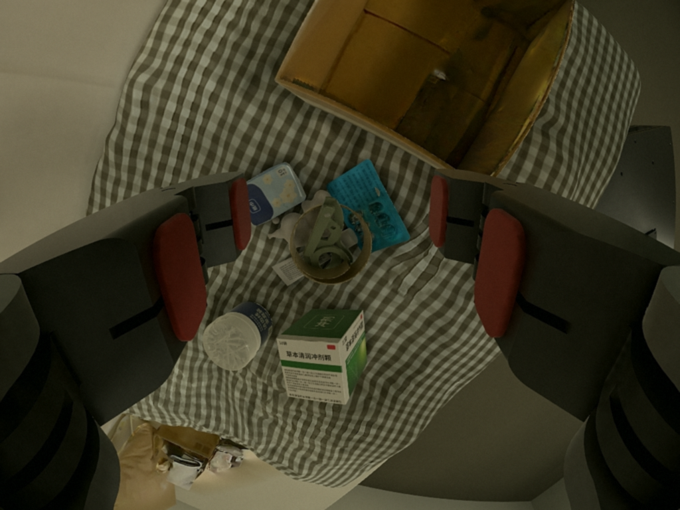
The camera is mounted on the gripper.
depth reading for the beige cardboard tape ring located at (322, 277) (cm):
30.2
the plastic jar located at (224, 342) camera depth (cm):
30.7
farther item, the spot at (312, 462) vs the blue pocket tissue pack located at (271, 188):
spot at (312, 462)
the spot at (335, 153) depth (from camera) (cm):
30.8
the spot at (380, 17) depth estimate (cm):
23.9
